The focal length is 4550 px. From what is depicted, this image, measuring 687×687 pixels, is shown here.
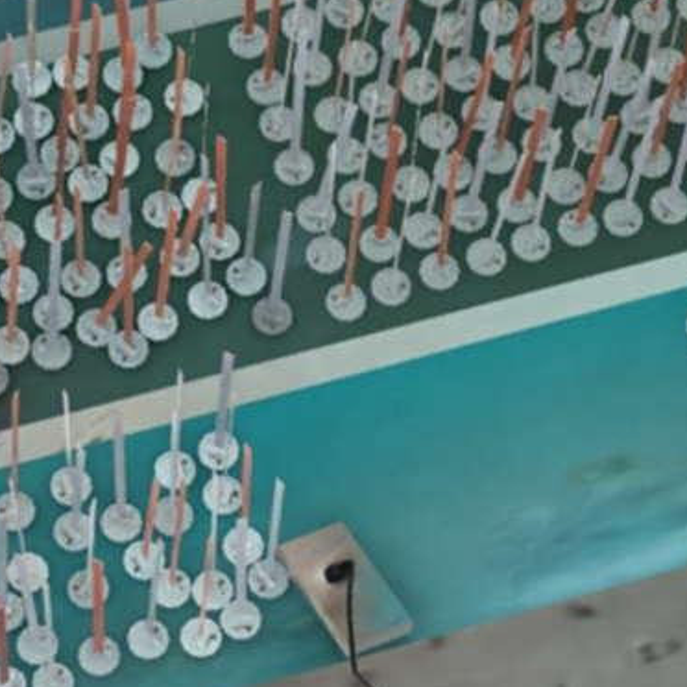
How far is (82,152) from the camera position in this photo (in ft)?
15.494

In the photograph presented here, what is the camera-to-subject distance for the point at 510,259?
479.3 centimetres

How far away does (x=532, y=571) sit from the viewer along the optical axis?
15.327 ft

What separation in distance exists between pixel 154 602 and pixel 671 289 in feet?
2.231

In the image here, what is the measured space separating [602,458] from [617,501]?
0.159 ft

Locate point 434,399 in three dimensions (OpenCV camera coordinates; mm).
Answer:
(95, 59, 4732)

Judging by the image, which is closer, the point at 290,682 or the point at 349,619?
the point at 349,619

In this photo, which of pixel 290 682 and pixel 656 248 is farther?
pixel 290 682

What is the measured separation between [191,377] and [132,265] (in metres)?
0.258

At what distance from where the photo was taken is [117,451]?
449.6 centimetres

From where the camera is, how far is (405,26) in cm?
484.1

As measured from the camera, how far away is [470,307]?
4.771 metres

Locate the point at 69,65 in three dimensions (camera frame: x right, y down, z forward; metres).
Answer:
(-0.273, -0.277, 4.531)

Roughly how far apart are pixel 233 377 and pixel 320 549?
0.221 metres

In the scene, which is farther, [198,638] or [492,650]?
[492,650]

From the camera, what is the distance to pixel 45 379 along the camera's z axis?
471.4 centimetres

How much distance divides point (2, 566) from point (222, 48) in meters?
0.684

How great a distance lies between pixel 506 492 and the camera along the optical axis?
4700 mm

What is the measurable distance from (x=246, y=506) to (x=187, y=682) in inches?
7.94

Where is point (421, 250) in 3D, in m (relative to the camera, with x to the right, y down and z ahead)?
(0.083, -0.098, 4.791)

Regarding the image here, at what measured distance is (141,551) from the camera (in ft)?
15.216
